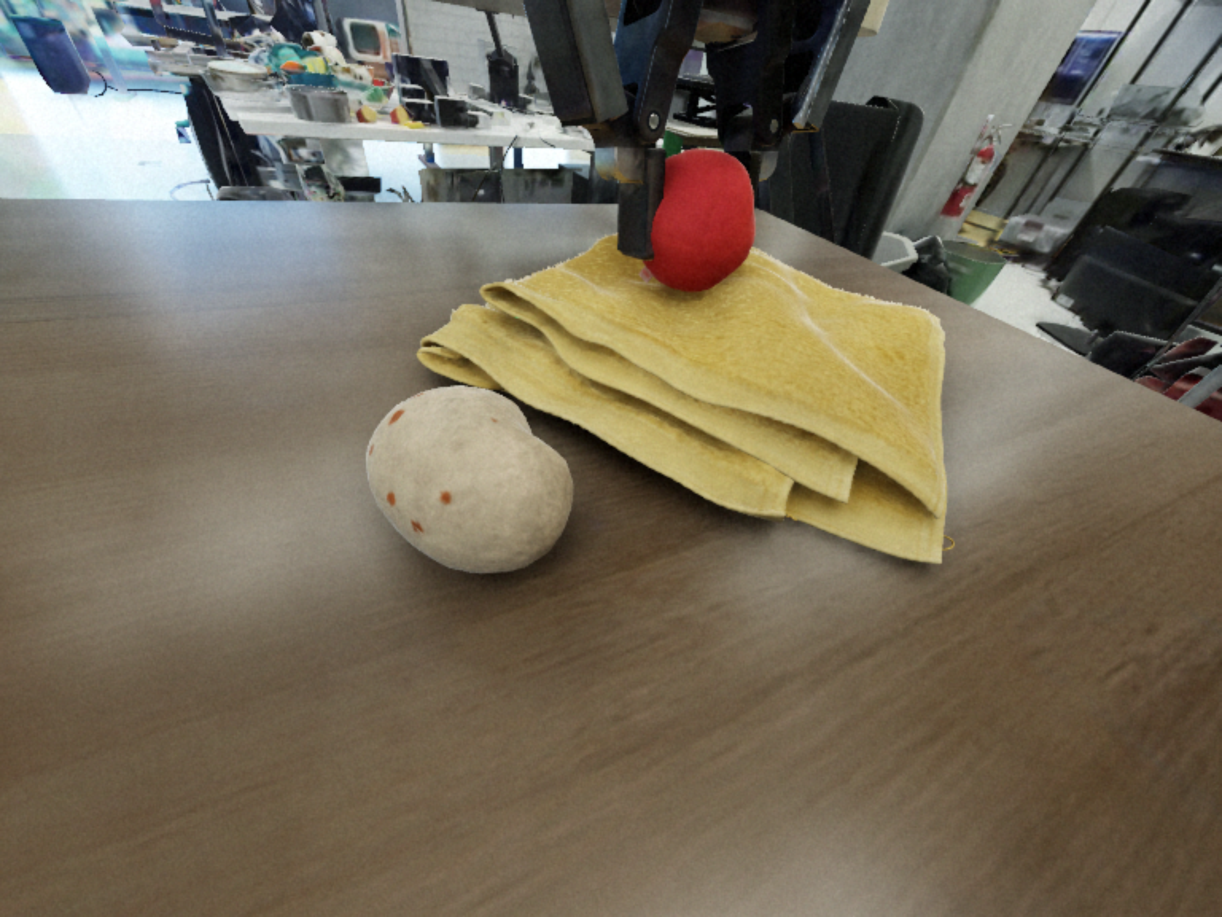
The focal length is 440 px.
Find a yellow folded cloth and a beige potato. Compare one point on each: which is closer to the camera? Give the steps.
Yellow folded cloth: pixel (731, 376), depth ≈ 15.4 cm
Beige potato: pixel (439, 475), depth ≈ 8.9 cm
Comparison: 8.9 < 15.4
Closer to the camera: beige potato
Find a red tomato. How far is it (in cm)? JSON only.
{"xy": [705, 226], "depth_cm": 16.4}
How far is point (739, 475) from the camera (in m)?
0.14
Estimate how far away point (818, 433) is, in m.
0.14
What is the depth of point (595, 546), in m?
0.12
